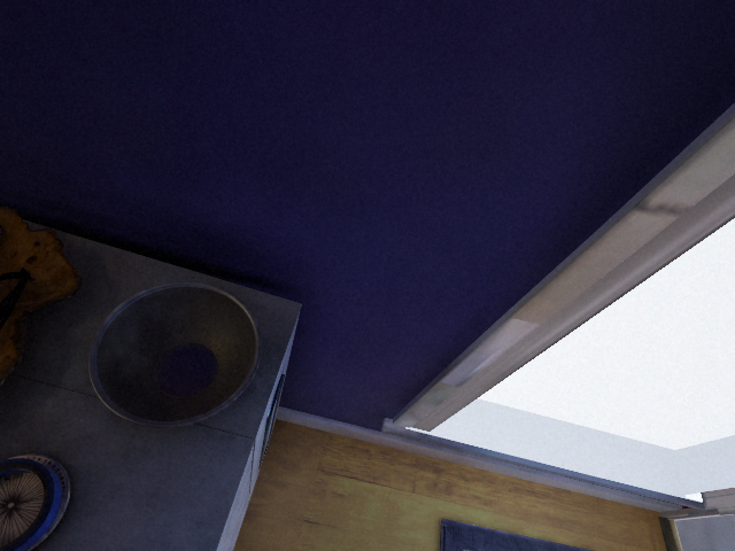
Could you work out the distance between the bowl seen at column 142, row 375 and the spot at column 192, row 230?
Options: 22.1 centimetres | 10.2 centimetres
22.1 centimetres
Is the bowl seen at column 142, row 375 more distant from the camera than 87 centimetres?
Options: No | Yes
No
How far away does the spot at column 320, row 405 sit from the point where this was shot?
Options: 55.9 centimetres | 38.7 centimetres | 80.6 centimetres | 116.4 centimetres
116.4 centimetres
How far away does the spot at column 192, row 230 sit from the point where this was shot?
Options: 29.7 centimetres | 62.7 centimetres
62.7 centimetres
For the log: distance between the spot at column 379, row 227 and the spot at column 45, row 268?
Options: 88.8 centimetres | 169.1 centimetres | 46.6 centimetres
46.6 centimetres
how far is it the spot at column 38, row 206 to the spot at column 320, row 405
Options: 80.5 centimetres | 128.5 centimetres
80.5 centimetres
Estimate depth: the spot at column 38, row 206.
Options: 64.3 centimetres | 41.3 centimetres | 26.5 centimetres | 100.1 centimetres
64.3 centimetres
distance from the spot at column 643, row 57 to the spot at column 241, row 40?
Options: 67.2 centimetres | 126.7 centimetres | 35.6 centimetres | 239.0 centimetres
35.6 centimetres
